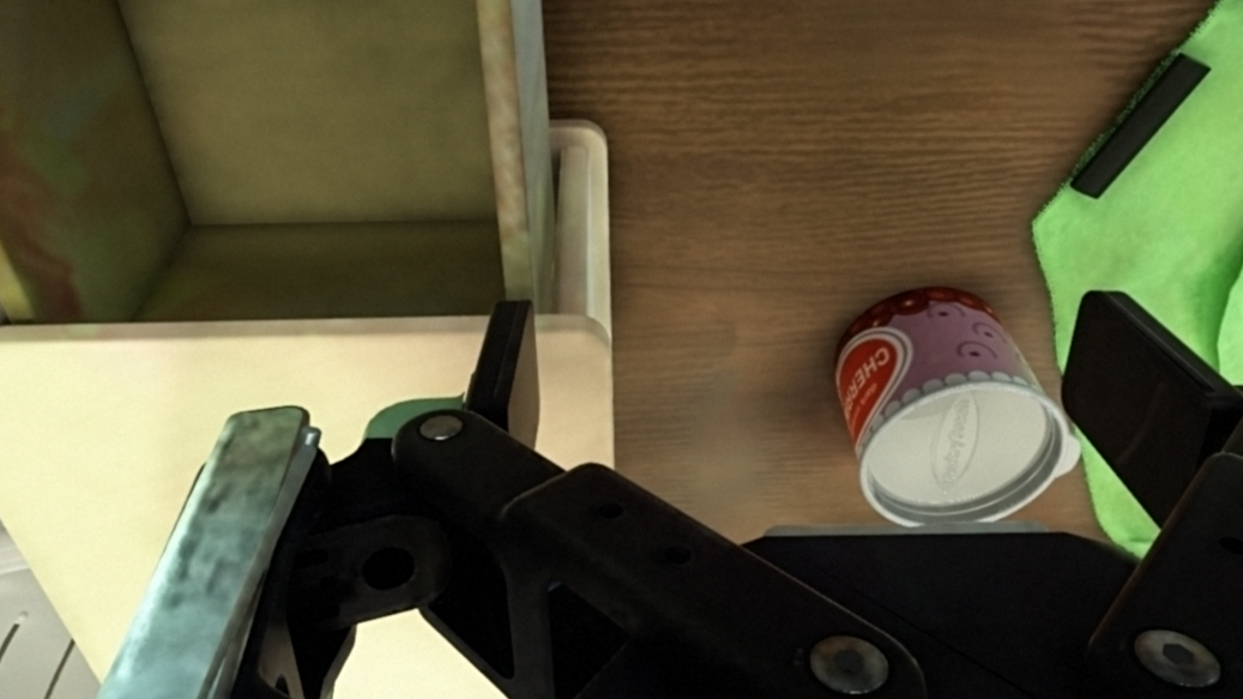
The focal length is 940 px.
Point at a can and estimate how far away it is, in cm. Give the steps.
Pixel: (894, 333)
Edges: (838, 391), (1006, 330)
Apparent span = sqrt((1006 - 838)^2 + (391 - 330)^2) = 179 px
Actual span: about 5.9 cm
Depth = focal length * actual span / apparent span = 940 * 5.9 / 179 = 31.0 cm
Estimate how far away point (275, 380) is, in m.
0.203
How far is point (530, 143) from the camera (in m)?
0.205
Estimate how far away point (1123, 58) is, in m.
0.276
